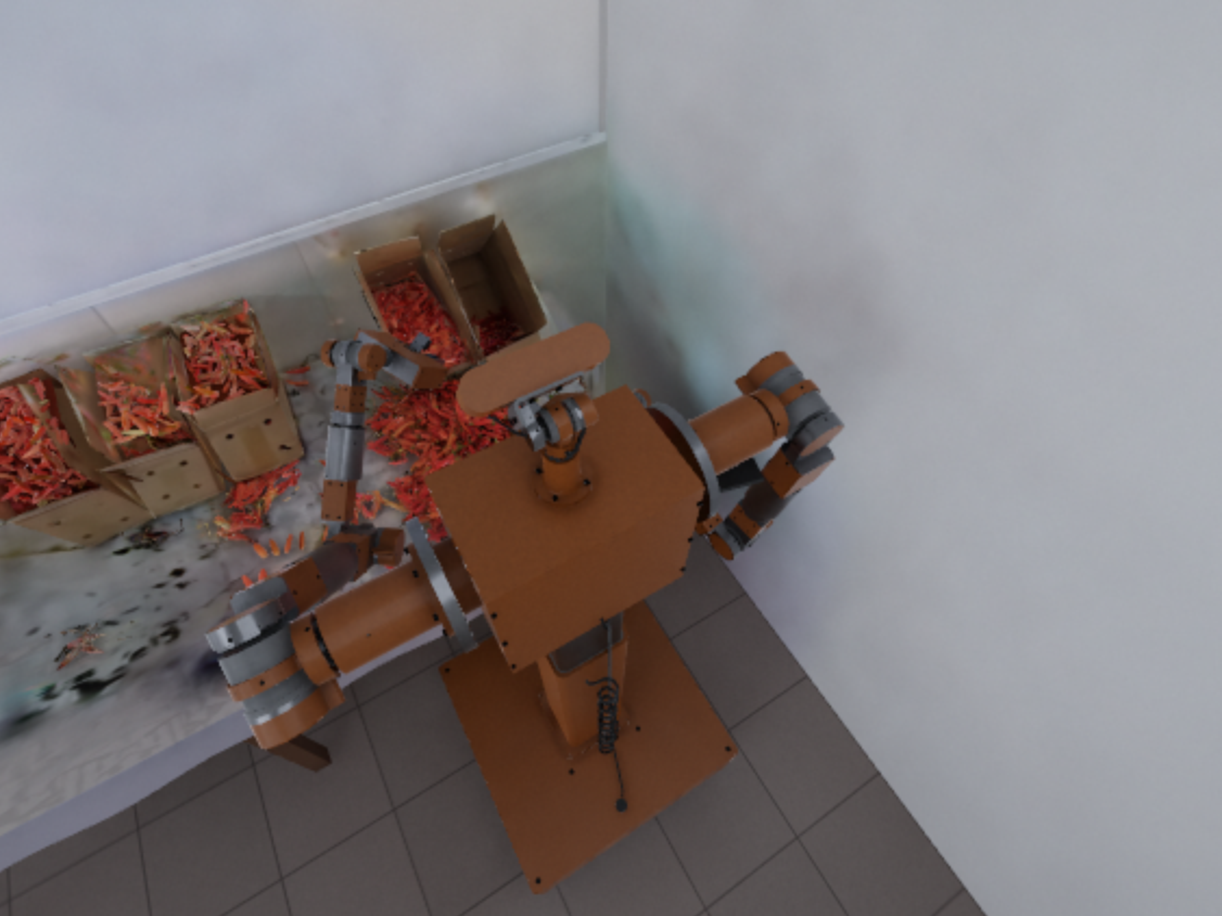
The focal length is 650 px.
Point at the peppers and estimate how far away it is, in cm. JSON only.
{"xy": [131, 422], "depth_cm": 126.5}
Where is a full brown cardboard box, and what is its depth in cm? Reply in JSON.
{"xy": [233, 430], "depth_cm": 134.0}
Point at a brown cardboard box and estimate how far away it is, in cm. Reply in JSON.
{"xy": [465, 261], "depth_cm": 167.6}
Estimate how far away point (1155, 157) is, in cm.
66.9
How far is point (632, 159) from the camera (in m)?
1.587
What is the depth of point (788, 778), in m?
1.780
